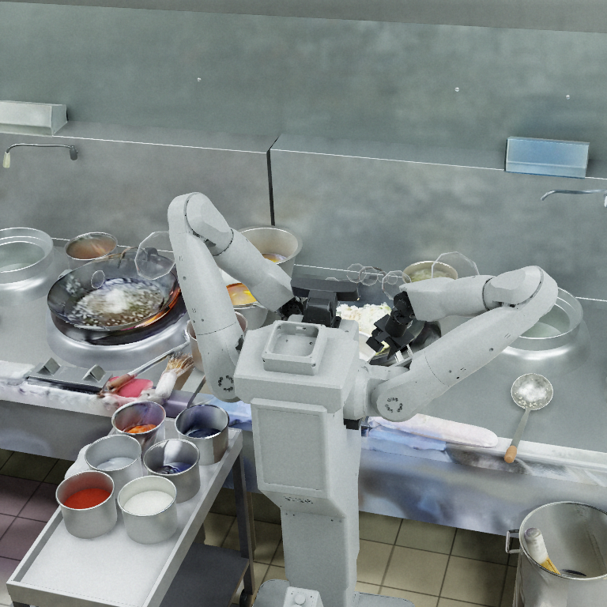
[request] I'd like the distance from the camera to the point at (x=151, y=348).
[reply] Maybe 3.71 meters.
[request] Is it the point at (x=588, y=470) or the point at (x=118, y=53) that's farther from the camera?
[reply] I think the point at (x=118, y=53).
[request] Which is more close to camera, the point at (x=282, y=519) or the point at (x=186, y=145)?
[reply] It looks like the point at (x=282, y=519) is nearer.
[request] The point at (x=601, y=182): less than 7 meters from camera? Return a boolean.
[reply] True
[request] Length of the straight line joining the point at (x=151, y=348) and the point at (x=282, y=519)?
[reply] I'd say 0.94 meters.
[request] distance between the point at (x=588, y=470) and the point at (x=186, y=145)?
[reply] My estimate is 1.83 meters.
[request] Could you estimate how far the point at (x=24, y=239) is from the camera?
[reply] Approximately 4.29 meters.
